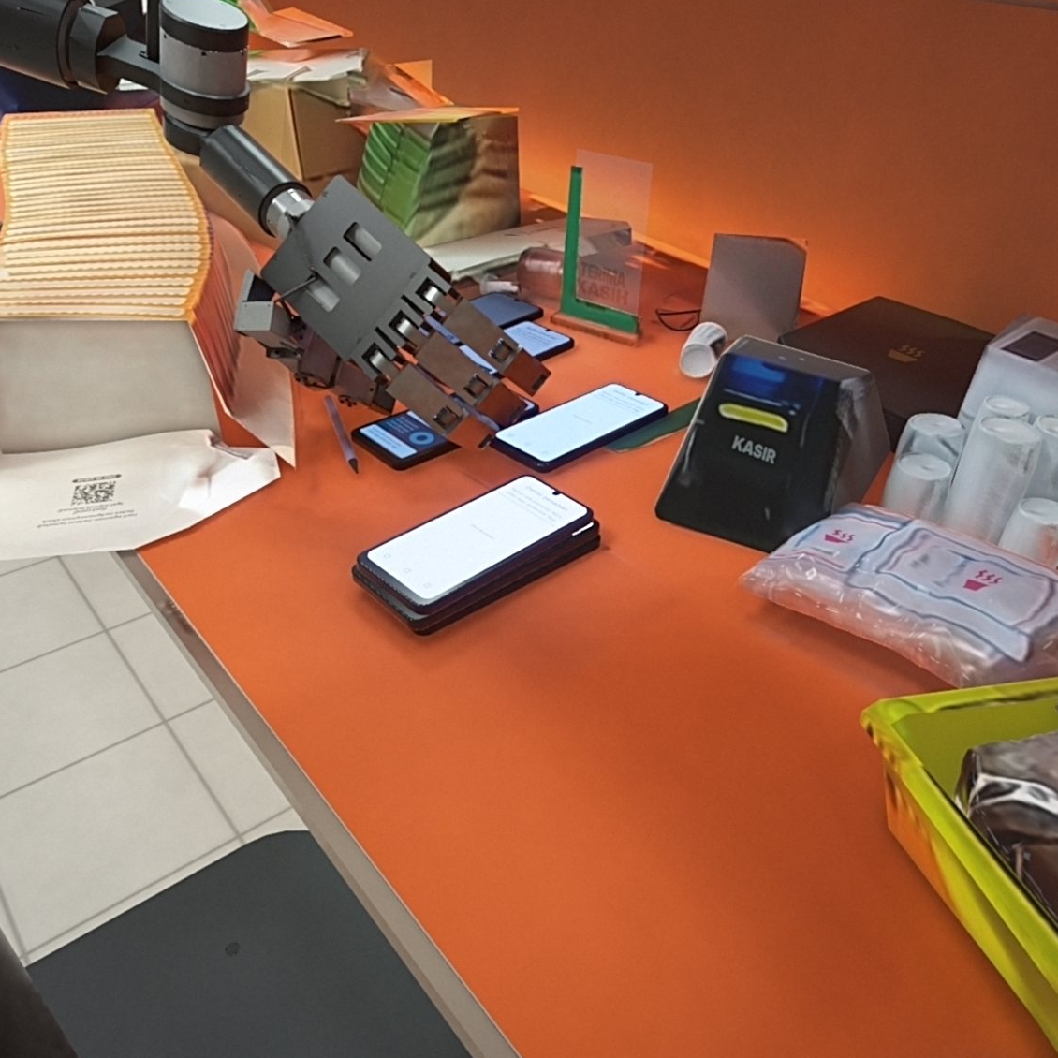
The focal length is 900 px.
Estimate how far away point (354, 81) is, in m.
1.092
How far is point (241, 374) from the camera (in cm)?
78.2
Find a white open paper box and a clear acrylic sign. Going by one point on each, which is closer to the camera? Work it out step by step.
White open paper box: pixel (167, 488), depth ≈ 70.4 cm
Clear acrylic sign: pixel (614, 198), depth ≈ 93.1 cm
Compare the depths: 70.4 < 93.1
Closer to the camera: white open paper box
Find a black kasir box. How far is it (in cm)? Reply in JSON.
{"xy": [765, 403], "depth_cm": 68.6}
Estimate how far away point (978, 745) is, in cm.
46.4
